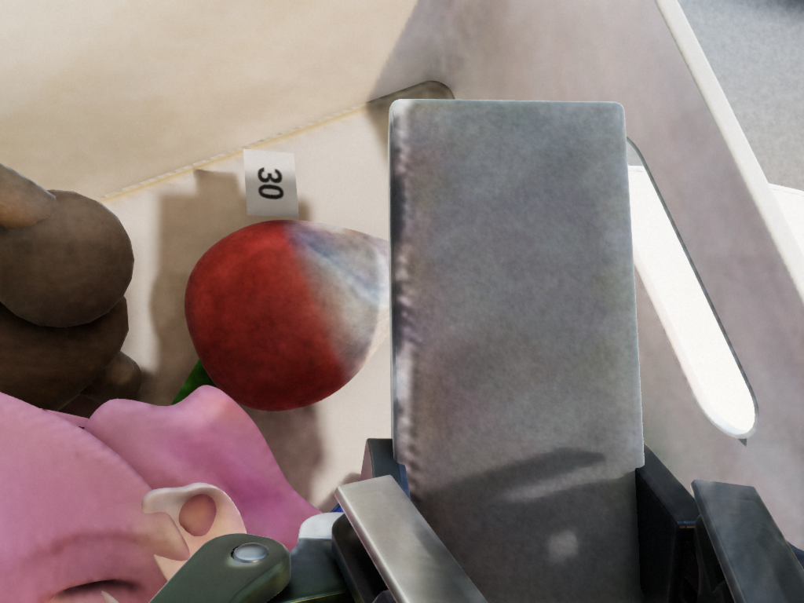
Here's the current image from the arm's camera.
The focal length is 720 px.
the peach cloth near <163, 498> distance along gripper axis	4.1cm
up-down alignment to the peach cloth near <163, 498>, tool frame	down: 2.7cm
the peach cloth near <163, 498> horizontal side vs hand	left
